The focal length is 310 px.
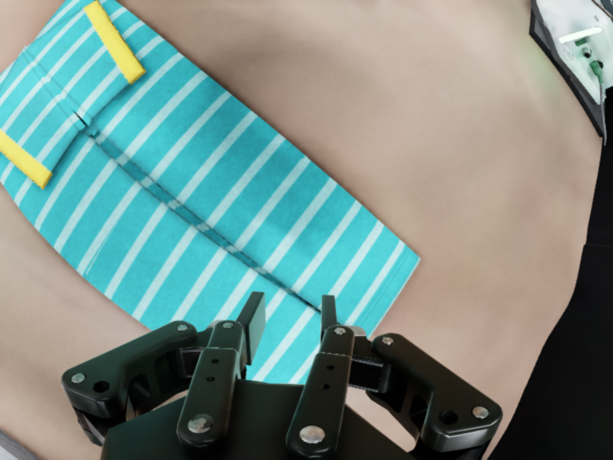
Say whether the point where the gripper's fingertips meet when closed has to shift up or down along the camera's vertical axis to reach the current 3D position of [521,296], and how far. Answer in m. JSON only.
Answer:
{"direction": "down", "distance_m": 0.038}

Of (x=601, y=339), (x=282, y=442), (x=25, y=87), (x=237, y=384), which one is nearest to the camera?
(x=282, y=442)

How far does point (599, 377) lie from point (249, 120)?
19.34 inches

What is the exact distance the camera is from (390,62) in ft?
0.79

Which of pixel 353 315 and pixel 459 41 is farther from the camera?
pixel 459 41

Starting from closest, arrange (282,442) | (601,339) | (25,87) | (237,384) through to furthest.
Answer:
(282,442) < (237,384) < (25,87) < (601,339)

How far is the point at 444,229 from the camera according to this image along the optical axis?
26.3cm

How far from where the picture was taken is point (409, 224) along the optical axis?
0.25 m

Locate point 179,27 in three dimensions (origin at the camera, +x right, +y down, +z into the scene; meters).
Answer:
(-0.103, -0.164, 0.195)

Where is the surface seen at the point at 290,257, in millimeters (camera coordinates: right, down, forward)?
(-12, 20, 218)

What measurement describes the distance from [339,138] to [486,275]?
8.25 inches

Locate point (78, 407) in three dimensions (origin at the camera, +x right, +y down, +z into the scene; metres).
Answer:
(-0.071, 0.055, 0.065)

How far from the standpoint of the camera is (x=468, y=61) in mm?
266

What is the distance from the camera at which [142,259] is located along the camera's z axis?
192mm

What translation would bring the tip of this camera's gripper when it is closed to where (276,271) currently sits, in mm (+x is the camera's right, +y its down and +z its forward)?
(-14, -14, 55)

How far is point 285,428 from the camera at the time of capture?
0.07 metres

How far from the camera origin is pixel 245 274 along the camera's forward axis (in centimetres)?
21.1

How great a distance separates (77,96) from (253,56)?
0.14 meters

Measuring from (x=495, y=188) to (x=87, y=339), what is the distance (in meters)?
0.41

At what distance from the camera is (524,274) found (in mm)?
301

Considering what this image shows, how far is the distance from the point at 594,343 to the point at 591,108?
38.7 cm

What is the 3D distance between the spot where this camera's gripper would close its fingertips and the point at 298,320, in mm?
66

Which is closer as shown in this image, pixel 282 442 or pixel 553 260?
pixel 282 442

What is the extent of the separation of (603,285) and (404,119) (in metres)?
0.40

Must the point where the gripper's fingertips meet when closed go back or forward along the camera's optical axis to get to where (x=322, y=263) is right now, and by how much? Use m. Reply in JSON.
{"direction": "forward", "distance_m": 0.064}

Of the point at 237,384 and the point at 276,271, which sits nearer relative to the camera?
the point at 237,384

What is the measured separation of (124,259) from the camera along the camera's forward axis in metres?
0.19
